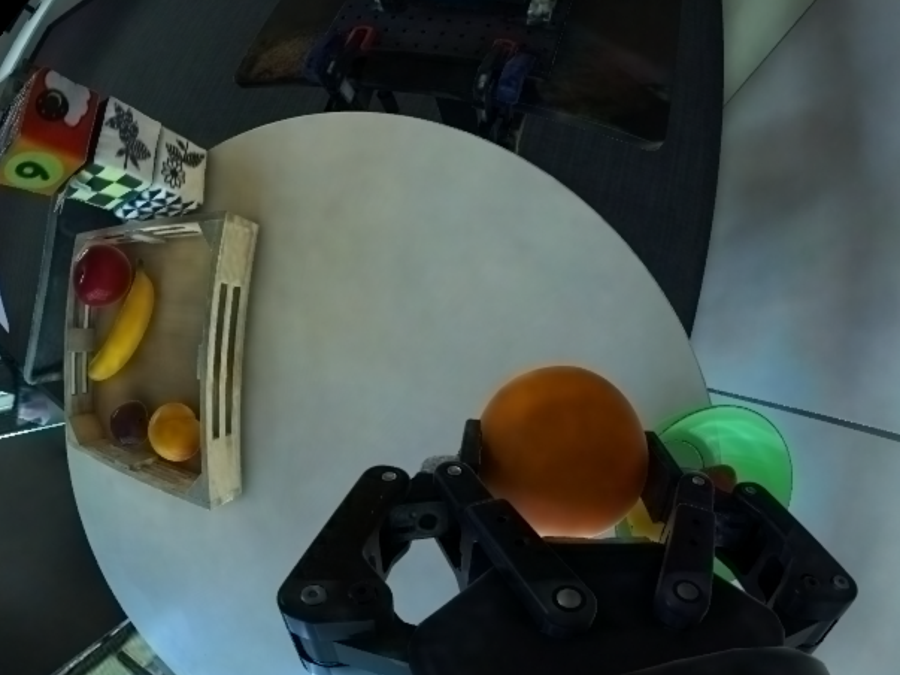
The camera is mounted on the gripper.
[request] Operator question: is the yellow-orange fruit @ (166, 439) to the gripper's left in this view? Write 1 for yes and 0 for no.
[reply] 1
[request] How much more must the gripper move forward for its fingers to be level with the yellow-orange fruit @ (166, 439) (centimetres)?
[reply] 10.5 cm
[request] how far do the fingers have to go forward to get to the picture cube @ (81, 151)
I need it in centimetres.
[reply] 5.9 cm
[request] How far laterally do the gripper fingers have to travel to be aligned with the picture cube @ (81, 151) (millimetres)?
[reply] left by 364 mm
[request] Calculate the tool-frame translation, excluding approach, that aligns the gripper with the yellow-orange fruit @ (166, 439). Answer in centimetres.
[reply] left by 34.4 cm, down by 7.9 cm
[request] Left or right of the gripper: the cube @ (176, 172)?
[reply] left
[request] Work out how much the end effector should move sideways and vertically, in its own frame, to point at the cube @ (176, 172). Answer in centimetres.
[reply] left by 35.5 cm, up by 18.2 cm
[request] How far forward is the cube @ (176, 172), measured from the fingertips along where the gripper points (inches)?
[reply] 7.1 in
